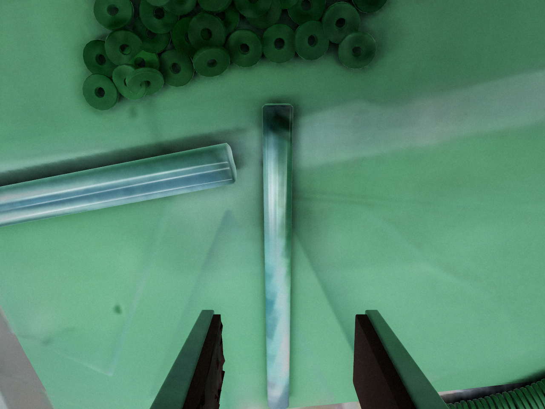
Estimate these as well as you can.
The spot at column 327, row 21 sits 105 millimetres from the camera.
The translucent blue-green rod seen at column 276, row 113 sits 114 millimetres from the camera.
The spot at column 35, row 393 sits 168 millimetres from the camera.
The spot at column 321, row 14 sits 105 millimetres from the camera.
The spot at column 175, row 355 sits 158 millimetres from the camera.
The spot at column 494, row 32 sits 110 millimetres from the camera.
